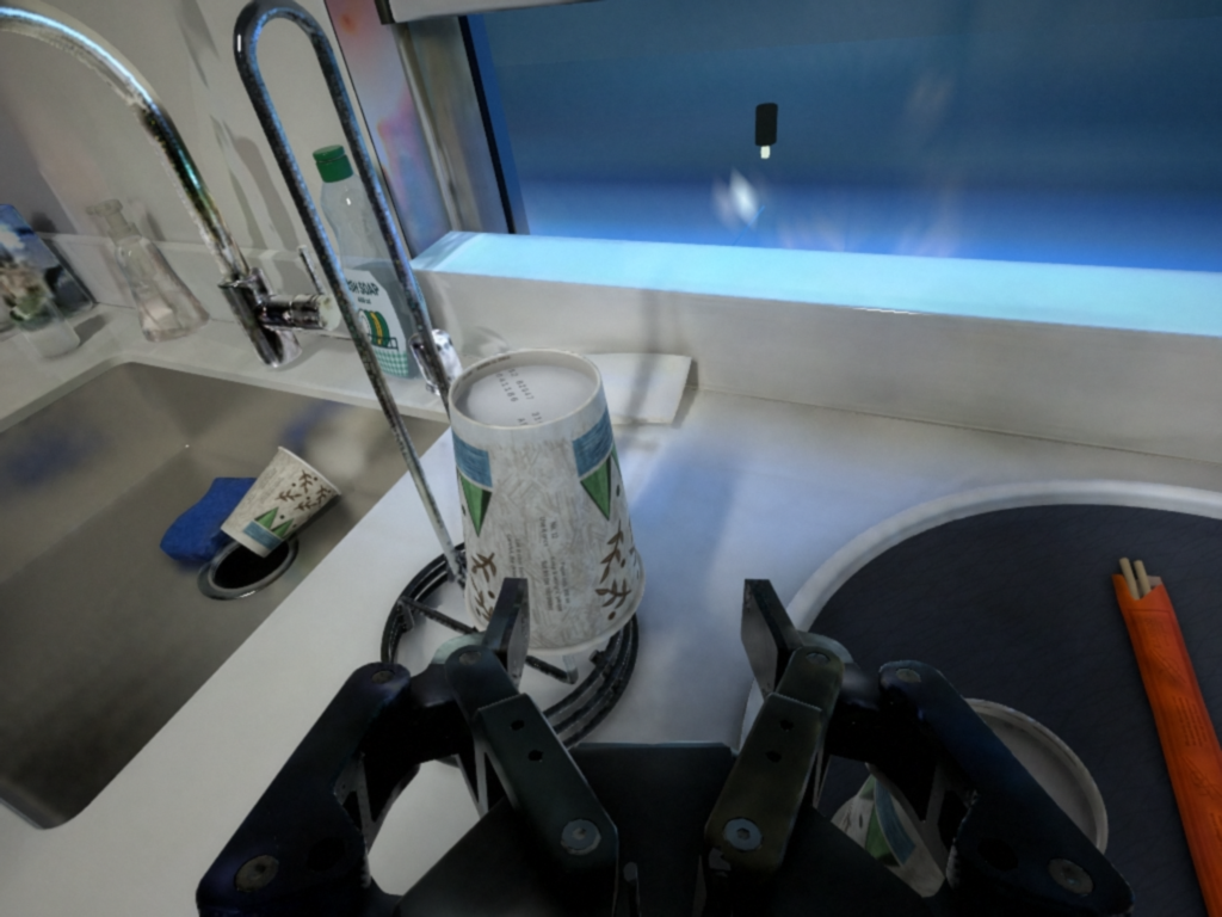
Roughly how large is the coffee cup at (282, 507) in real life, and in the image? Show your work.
True size ≈ 11.5 cm
Edge pixels: (252, 550), (312, 467)
Size in pixels = √((312 − 252)² + (550 − 467)²) = 102 px
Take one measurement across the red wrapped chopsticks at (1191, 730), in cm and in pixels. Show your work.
True size ≈ 2.7 cm
Edge pixels: (1159, 740), (1212, 725)
Size in pixels = √((1212 − 1159)² + (740 − 725)²) = 55 px
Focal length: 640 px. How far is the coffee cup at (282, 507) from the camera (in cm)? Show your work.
Depth = focal length × true size / size in pixels = 640 × 11.5 / 102 = 72.2 cm
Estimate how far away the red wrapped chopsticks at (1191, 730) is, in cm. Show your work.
Depth = focal length × true size / size in pixels = 640 × 2.7 / 55 = 31.4 cm
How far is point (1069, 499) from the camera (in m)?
0.427
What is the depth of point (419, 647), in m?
0.430
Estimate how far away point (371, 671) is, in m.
0.143
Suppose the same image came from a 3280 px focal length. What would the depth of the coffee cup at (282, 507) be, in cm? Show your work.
Depth = focal length × true size / size in pixels = 3280 × 11.5 / 102 = 369.8 cm
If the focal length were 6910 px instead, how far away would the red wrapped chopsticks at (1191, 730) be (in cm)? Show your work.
Depth = focal length × true size / size in pixels = 6910 × 2.7 / 55 = 339.2 cm
